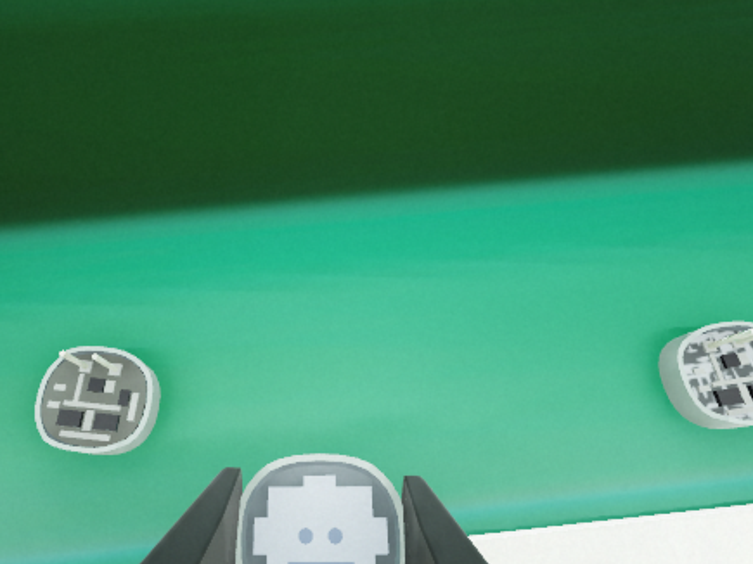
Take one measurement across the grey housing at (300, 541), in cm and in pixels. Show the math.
Physical size ~ 2.8 cm
Edge pixels: (237, 541), (402, 541)
Size in the image = 402 - 237 = 165 px
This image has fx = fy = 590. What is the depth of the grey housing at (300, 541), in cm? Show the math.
Distance from the camera = focal length * physical size / size in the image = 590 * 2.8 / 165 = 10.0 cm
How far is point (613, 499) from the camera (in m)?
0.149
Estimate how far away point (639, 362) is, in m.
0.162
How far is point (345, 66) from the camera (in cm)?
20.3
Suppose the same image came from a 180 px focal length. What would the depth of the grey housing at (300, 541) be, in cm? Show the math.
Distance from the camera = focal length * physical size / size in the image = 180 * 2.8 / 165 = 3.1 cm
